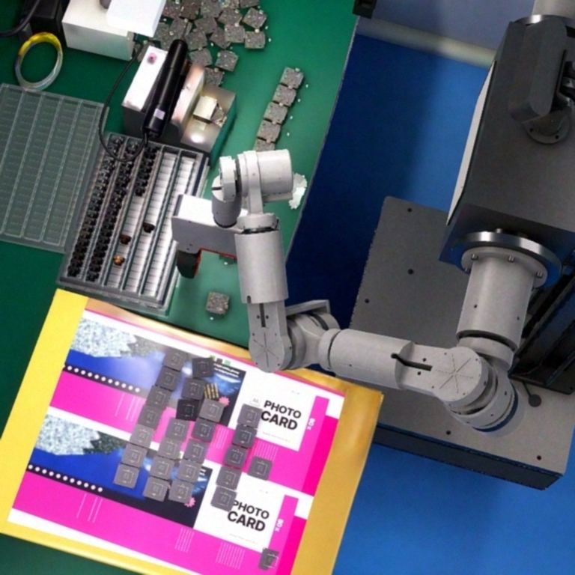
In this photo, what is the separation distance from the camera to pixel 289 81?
2603 millimetres

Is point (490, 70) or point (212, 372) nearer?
point (490, 70)

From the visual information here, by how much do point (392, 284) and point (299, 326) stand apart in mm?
871

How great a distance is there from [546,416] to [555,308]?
435 mm

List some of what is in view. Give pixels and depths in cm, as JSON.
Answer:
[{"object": "sensor board", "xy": [218, 498], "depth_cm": 228.0}, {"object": "circuit board module", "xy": [253, 18], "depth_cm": 264.7}]

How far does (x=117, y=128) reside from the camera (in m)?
2.566

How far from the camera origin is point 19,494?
226.6cm

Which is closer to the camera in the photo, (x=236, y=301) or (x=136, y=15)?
(x=136, y=15)

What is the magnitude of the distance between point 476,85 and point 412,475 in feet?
3.531

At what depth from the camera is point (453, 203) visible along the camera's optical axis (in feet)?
6.857

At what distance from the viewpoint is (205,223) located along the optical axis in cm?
214.7

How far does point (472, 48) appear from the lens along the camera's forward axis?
351.9 centimetres

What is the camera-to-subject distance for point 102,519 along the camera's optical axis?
225.6 cm

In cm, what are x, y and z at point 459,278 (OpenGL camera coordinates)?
(37.9, 2.1, -289.7)

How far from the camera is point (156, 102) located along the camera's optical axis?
2.385 m

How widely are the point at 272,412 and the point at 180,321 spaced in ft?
0.827

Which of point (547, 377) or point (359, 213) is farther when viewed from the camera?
point (359, 213)

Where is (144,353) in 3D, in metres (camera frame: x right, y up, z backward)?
(-0.260, -0.119, -2.379)
